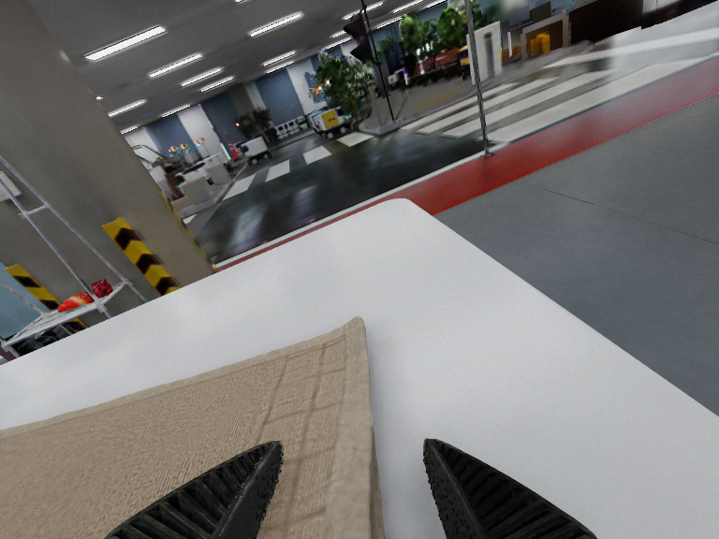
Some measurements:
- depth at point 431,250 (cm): 31.3
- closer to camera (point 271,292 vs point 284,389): point 284,389
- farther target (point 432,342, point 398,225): point 398,225
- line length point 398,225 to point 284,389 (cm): 25.2
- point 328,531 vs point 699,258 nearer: point 328,531
